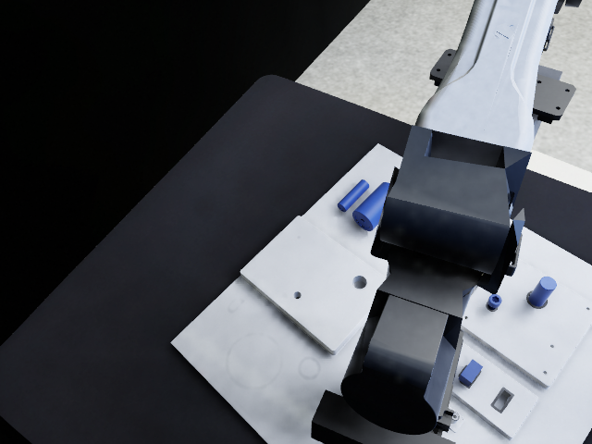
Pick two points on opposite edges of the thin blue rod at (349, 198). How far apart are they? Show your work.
True size ≈ 5.2 cm
Endpoints: (339, 209), (367, 181)
Size in the image = √((367 - 339)² + (209 - 181)²) = 40 px
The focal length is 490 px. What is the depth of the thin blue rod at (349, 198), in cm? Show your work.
Distance from the camera = focal length · true size / size in the image = 490 · 5.2 / 40 = 63.7 cm
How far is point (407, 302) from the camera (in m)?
0.285
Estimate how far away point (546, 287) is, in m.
0.503
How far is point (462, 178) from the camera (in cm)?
27.4
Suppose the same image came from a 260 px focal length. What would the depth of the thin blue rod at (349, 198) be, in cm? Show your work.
Distance from the camera = focal length · true size / size in the image = 260 · 5.2 / 40 = 33.8 cm
